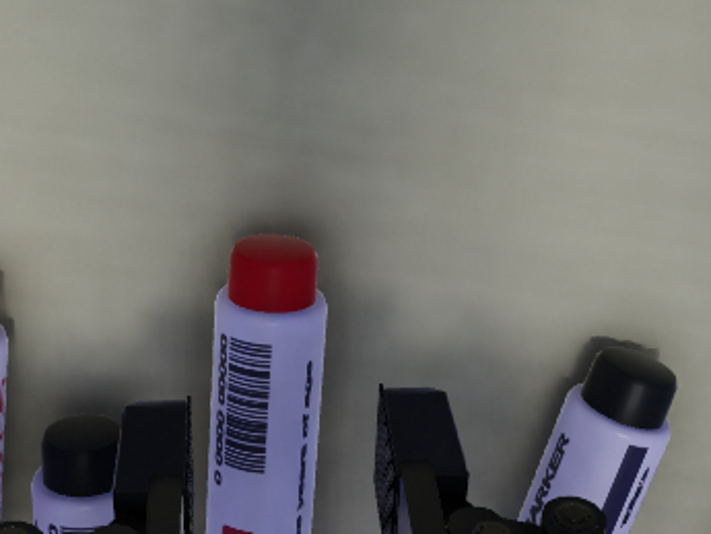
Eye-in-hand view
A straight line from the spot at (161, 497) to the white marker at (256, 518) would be 5.2 centimeters long.
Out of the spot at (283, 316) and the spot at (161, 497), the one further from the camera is the spot at (283, 316).
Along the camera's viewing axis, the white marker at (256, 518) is 20.4 centimeters out.
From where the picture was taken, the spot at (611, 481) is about 20.7 centimeters away.
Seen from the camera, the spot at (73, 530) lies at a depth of 20.2 centimeters.
